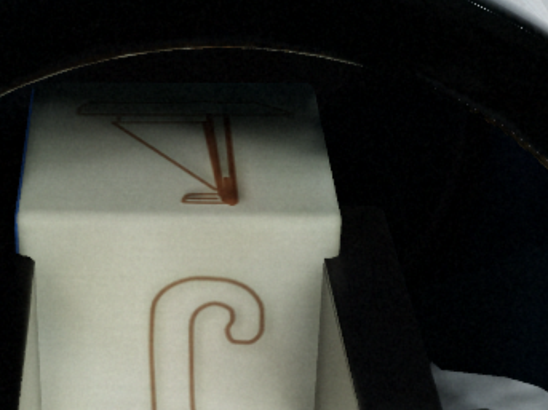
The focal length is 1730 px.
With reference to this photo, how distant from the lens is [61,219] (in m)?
0.155

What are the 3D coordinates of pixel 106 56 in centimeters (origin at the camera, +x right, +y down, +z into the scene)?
(-1.4, -1.3, 14.7)

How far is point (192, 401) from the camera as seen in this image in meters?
0.165

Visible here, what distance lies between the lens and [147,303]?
0.524ft

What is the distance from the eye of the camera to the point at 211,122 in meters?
0.173

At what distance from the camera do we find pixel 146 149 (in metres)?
0.167

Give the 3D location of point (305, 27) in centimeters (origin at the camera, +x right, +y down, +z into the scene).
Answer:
(0.3, -1.5, 14.6)

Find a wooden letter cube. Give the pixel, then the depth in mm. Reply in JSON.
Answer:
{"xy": [182, 316], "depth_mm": 161}

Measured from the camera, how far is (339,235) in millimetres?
158

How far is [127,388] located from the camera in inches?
6.47

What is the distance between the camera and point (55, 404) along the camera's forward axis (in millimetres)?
165
